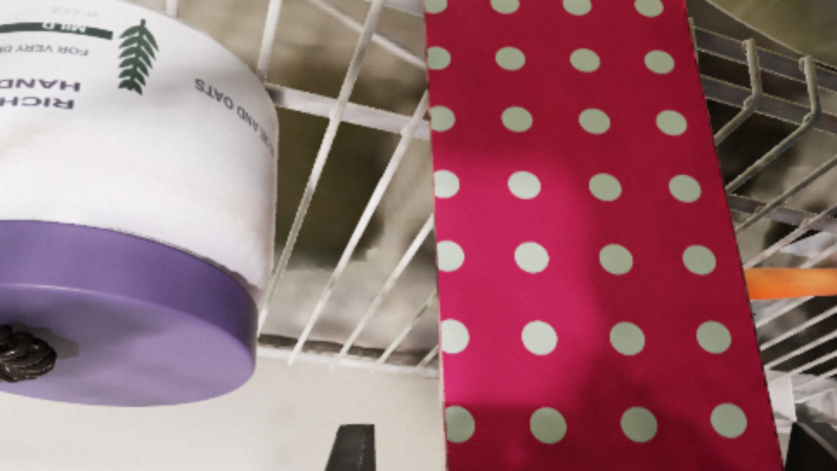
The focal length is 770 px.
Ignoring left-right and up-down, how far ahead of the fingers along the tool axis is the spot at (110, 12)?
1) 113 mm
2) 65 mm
2
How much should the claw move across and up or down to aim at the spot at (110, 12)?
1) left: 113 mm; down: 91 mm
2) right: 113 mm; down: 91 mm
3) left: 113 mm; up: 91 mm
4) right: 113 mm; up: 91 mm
3
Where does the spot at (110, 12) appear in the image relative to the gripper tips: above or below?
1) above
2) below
1
